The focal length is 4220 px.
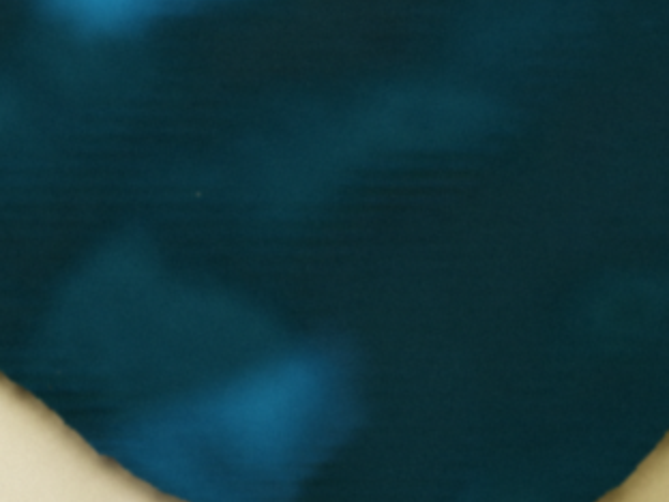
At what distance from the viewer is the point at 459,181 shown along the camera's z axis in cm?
57.7

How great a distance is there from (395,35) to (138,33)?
35 mm

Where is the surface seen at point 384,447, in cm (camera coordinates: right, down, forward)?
(0.7, 2.7, 57.1)

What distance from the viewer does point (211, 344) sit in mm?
569

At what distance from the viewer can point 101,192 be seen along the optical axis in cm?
57.5

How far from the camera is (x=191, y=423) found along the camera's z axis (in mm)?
568

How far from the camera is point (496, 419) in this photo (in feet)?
1.876

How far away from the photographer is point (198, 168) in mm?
575

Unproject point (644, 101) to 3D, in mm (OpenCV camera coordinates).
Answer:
(43, -20, 580)

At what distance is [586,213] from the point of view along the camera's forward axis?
22.73 inches

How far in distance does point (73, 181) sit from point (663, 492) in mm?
91

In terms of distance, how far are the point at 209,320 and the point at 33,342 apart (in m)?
0.024

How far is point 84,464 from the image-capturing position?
22.66 inches

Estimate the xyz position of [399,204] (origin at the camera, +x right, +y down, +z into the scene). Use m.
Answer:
(0.009, -0.006, 0.577)

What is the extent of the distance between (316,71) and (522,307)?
0.043 m

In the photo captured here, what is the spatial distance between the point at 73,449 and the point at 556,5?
90 mm

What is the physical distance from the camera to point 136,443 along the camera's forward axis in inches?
22.40

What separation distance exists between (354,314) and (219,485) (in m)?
0.030
